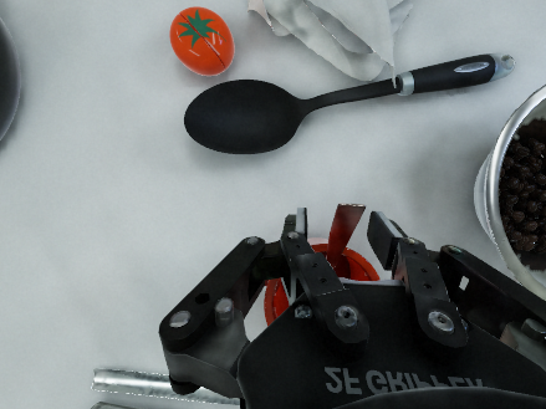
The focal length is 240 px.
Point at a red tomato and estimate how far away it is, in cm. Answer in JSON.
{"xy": [194, 40], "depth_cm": 22.3}
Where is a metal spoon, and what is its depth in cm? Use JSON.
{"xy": [343, 219], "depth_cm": 14.4}
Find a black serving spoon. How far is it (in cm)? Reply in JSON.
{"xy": [263, 118], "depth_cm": 26.2}
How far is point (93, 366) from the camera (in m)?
0.27
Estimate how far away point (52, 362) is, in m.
0.27
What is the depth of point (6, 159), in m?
0.27
